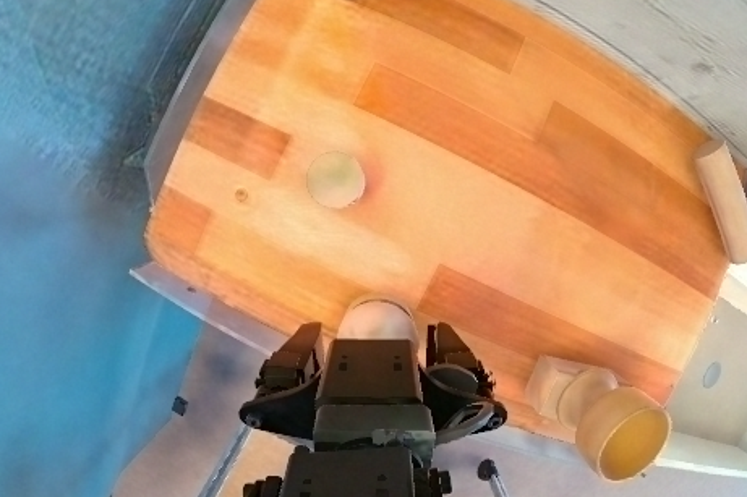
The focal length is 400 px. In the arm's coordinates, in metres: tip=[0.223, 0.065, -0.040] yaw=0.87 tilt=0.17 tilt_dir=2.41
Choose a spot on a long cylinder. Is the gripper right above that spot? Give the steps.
Long cylinder: pixel (729, 193)
Going straight down, the gripper lands at: (374, 326)
Offset right in the picture ≈ 0.240 m
Offset up in the picture ≈ 0.078 m
Picture right, in the arm's axes = (cos(yaw), sin(yaw)) = (cos(0.87), sin(0.87)) = (0.645, 0.764)
Picture up, in the arm's axes = (-sin(yaw), cos(yaw)) = (-0.764, 0.645)
Move = offset right × picture right + offset up × picture up = 0.240 × (0.645, 0.764) + 0.078 × (-0.764, 0.645) = (0.095, 0.234) m
Target = tip + move = (0.223, 0.065) + (0.095, 0.234) = (0.318, 0.299) m
Distance to move = √(0.095² + 0.234²) = 0.253 m
Lined up (within 0.02 m)? 0.253 ≥ 0.02, so no
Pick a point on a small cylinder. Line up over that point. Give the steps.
Small cylinder: pixel (336, 167)
Going straight down, the gripper lands at: (374, 326)
Offset right in the picture ≈ -0.019 m
Offset up in the picture ≈ 0.087 m
Picture right, in the arm's axes = (cos(yaw), sin(yaw)) = (cos(0.87), sin(0.87)) = (0.645, 0.764)
Picture up, in the arm's axes = (-sin(yaw), cos(yaw)) = (-0.764, 0.645)
Move = offset right × picture right + offset up × picture up = -0.019 × (0.645, 0.764) + 0.087 × (-0.764, 0.645) = (-0.079, 0.042) m
Target = tip + move = (0.223, 0.065) + (-0.079, 0.042) = (0.144, 0.107) m
Distance to move = √((-0.079)² + 0.042²) = 0.089 m
Lined up to begin with (within 0.02 m)? 0.089 ≥ 0.02, so no
